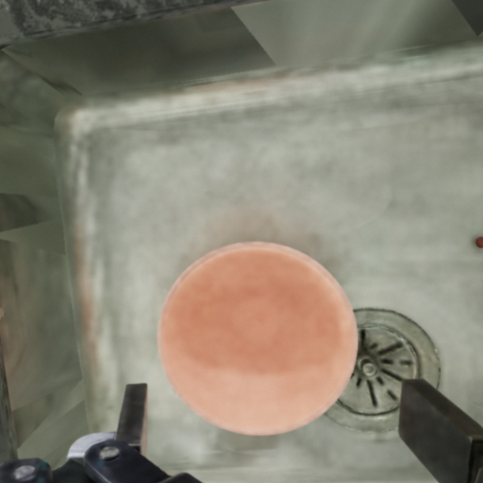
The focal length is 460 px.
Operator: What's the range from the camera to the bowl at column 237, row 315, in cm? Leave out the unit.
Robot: 41.7
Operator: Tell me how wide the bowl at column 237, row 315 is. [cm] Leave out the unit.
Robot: 14.9
